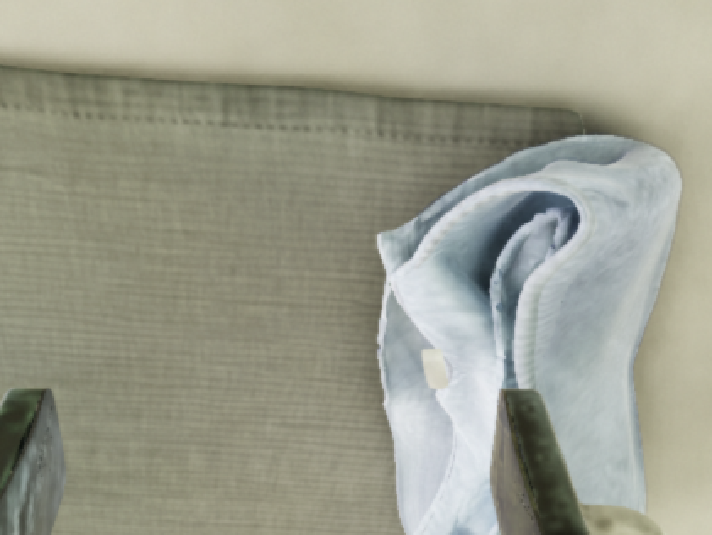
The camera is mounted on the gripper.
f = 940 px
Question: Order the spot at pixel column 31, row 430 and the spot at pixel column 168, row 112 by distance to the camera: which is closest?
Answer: the spot at pixel column 31, row 430

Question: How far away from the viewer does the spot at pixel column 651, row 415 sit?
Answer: 12.5 inches

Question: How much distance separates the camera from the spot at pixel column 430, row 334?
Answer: 9.4 inches

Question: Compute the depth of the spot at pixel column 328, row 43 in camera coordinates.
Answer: 9.8 inches

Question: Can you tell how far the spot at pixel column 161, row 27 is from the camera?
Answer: 9.6 inches

